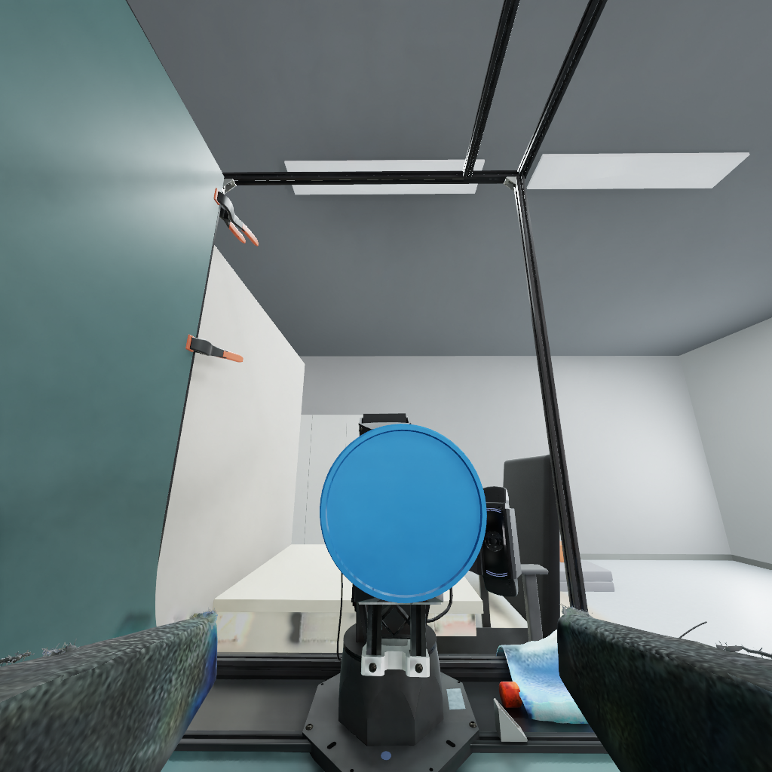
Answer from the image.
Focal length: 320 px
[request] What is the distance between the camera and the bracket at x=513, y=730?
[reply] approximately 355 millimetres
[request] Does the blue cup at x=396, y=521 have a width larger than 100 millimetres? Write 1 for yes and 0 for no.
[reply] 0
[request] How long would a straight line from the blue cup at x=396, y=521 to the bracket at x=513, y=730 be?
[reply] approximately 444 millimetres
